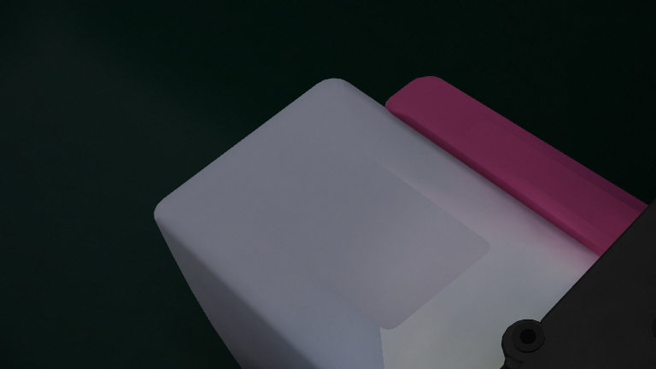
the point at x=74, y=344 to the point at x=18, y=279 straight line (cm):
4.4
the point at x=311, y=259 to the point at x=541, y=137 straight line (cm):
26.6
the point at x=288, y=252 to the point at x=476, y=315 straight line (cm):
5.1
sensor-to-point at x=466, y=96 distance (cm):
36.4
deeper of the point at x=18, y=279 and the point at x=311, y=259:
point at x=18, y=279
